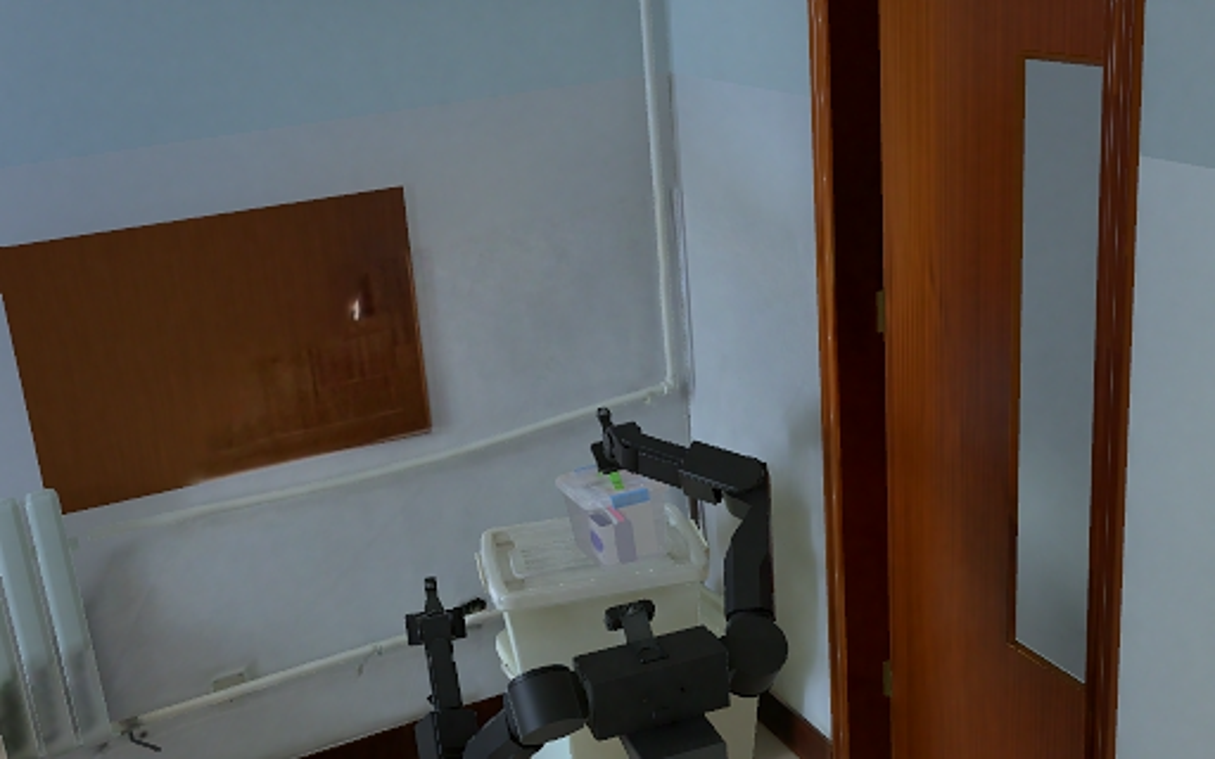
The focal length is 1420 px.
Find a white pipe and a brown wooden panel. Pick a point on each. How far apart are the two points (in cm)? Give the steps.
White pipe: at (383, 470), depth ≈ 345.2 cm
Brown wooden panel: at (107, 392), depth ≈ 314.9 cm
Gap across the image ≈ 59.6 cm
Depth gap = 345.2 - 314.9 = 30.3 cm
Total distance = √(gap across the image² + depth gap²) = √(59.6² + 30.3²) = 66.9 cm
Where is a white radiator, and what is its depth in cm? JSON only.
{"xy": [58, 719], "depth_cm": 321.5}
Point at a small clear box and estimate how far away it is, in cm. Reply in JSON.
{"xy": [620, 541], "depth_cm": 308.4}
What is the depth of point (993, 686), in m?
3.024
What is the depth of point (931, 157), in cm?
283.5
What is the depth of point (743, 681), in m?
2.600
